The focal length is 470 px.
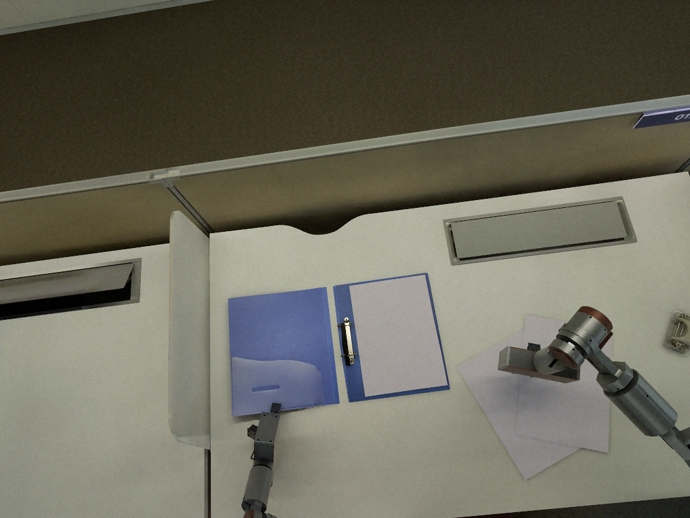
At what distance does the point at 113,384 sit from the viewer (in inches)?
51.12

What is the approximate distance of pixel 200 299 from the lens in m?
1.276

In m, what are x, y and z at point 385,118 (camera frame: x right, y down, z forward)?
(0.200, -0.698, 2.361)

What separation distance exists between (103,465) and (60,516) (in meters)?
0.152

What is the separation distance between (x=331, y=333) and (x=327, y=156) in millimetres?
466

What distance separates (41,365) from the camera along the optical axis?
1337 mm

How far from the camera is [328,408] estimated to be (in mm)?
1209

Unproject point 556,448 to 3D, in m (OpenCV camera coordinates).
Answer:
(0.503, 0.450, 1.128)

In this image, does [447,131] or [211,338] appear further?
[211,338]

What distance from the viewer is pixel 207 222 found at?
4.585 feet

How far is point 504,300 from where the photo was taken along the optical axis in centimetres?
125.9

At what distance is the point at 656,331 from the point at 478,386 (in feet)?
1.541

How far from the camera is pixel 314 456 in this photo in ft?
3.850

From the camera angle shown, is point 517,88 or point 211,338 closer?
point 211,338

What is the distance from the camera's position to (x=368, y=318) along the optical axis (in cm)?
127.2

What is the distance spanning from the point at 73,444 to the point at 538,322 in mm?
1267
